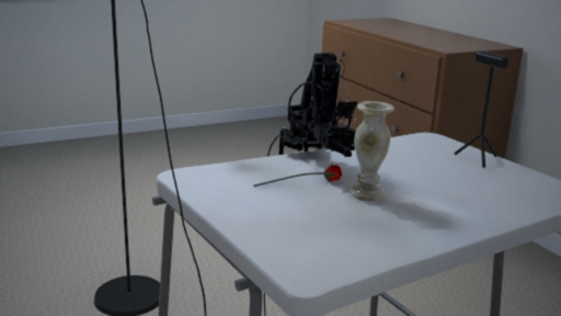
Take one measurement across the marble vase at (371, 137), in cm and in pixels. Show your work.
Actual span ≈ 20.8 cm
Opposite edges: (365, 200), (376, 101)
Span in pixels = √((376 − 365)² + (200 − 101)²) = 100 px
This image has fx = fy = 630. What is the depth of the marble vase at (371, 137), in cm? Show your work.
Distance from the camera = focal length × actual span ÷ span in pixels = 630 × 20.8 ÷ 100 = 131.0 cm
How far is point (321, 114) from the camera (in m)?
1.433
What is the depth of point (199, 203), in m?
1.280
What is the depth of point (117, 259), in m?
2.603
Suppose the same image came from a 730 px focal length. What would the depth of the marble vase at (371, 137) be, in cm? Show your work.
Distance from the camera = focal length × actual span ÷ span in pixels = 730 × 20.8 ÷ 100 = 151.8 cm
